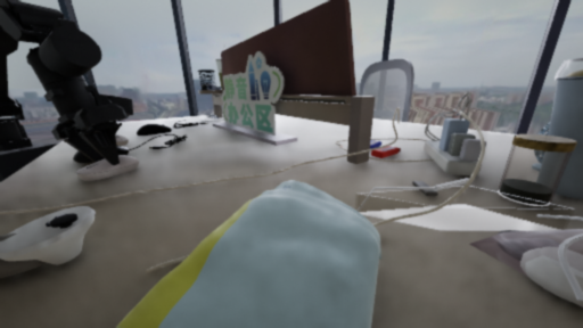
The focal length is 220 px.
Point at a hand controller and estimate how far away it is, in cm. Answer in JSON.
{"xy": [66, 240], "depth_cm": 18.6}
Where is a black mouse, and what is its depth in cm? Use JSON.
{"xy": [144, 131], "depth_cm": 78.1}
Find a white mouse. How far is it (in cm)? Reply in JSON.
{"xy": [98, 167], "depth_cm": 39.9}
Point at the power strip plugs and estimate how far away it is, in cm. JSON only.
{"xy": [452, 141], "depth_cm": 39.9}
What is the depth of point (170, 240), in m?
0.23
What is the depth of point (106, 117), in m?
0.36
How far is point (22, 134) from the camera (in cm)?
66.3
